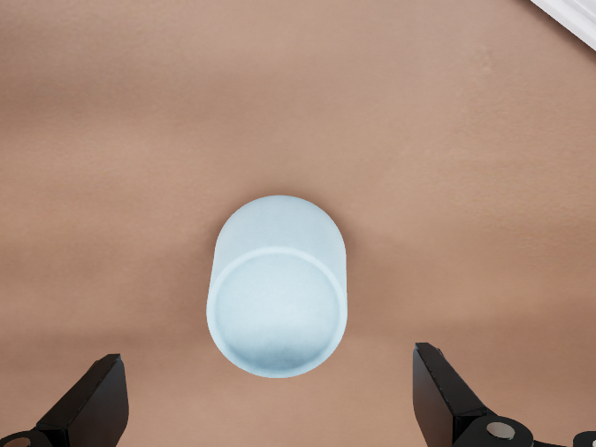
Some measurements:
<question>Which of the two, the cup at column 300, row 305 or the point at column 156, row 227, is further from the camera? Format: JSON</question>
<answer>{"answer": "point at column 156, row 227"}</answer>
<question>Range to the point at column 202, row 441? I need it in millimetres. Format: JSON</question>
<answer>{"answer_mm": 310}</answer>
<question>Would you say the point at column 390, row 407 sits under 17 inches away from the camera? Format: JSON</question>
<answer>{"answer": true}</answer>
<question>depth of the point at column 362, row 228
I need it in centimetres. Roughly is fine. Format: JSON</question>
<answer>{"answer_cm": 28}</answer>
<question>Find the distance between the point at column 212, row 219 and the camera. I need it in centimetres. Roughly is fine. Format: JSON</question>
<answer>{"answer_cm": 28}</answer>
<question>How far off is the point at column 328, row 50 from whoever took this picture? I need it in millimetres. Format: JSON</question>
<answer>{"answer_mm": 262}</answer>
